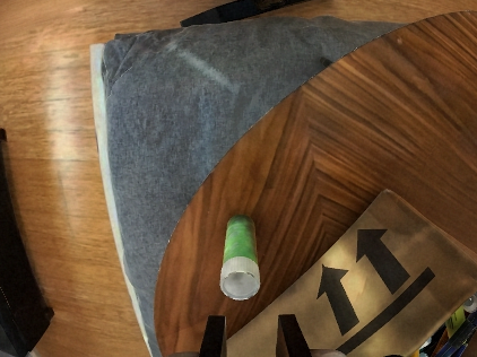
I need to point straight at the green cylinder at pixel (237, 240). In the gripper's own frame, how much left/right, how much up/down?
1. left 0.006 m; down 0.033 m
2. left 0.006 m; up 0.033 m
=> 2. left 0.006 m; up 0.033 m
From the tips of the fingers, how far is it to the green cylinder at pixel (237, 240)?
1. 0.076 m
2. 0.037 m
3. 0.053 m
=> 3. 0.053 m
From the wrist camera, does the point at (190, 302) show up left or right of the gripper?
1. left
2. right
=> 1. left
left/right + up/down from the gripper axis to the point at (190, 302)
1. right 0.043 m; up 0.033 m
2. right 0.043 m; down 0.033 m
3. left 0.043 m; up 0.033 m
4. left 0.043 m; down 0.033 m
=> 4. left 0.043 m; down 0.033 m
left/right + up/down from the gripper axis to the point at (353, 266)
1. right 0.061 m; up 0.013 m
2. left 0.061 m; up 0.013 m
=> 1. right 0.061 m; up 0.013 m
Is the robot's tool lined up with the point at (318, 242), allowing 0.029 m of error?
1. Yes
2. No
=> 2. No
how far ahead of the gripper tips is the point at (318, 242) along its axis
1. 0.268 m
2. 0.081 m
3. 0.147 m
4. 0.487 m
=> 2. 0.081 m
